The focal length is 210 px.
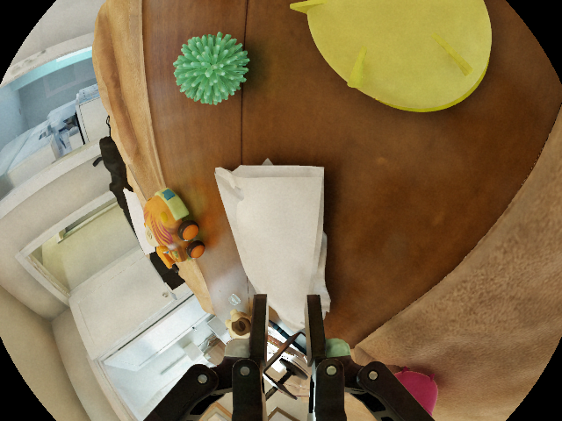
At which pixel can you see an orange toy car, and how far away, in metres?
(161, 226), 0.242 metres

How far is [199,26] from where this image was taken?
0.10 meters

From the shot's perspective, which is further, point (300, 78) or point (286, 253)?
point (286, 253)

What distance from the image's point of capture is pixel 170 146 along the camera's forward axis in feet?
0.71

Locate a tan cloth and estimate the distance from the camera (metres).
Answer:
(129,118), 0.283 metres

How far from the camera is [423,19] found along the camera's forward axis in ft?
0.07

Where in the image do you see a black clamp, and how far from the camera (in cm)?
(289, 367), 20.3 cm

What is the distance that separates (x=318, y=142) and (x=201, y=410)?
146 mm

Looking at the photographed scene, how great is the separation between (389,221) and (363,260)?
32 millimetres

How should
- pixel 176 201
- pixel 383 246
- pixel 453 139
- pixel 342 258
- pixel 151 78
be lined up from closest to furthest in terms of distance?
pixel 453 139, pixel 383 246, pixel 342 258, pixel 151 78, pixel 176 201

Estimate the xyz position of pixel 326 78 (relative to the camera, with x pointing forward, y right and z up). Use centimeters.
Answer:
(7.6, 1.9, 5.5)

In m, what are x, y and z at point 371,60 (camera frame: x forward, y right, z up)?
(0.036, 0.020, 0.034)

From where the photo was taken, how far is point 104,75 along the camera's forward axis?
0.22 m

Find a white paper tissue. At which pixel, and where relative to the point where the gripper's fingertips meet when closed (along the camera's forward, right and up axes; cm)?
(293, 216), offset (0.0, 0.4, 5.0)

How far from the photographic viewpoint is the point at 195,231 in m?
0.27

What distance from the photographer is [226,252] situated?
0.25m

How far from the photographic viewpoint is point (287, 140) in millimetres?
107

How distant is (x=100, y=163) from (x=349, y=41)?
203.8 centimetres

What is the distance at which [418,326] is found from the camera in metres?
0.10

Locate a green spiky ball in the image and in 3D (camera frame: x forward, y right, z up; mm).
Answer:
(214, 60), at (75, -30, 67)

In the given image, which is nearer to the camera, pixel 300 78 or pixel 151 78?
pixel 300 78

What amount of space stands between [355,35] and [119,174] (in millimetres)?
666
